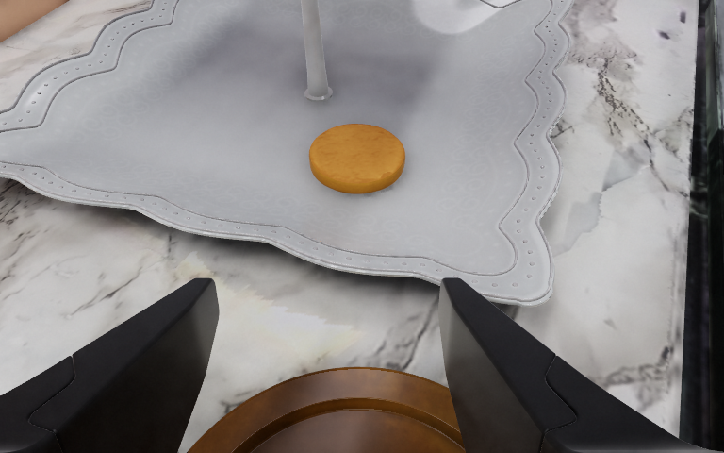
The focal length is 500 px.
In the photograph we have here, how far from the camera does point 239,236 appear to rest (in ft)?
0.561

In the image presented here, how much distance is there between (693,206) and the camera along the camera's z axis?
235 millimetres

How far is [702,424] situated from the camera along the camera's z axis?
0.546 ft

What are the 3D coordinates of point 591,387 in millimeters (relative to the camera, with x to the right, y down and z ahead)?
(32, 22, 69)

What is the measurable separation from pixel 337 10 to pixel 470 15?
0.085 metres

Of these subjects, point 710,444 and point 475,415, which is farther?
point 710,444

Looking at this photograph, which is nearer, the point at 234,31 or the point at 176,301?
the point at 176,301

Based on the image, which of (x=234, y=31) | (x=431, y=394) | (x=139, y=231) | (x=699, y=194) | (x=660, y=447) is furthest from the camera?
(x=234, y=31)

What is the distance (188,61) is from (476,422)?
0.264 meters

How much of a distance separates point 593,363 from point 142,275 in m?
0.164

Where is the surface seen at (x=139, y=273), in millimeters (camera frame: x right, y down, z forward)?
(-85, 18, 190)

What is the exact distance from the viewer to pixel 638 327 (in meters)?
0.175

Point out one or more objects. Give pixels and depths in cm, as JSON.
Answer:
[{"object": "orange cookie", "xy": [369, 159], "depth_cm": 21.7}]

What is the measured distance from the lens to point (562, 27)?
0.897ft

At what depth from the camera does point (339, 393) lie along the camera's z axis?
0.478ft

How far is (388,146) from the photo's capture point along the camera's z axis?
22.4cm

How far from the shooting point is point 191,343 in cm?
9.6

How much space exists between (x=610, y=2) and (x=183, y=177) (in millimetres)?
317
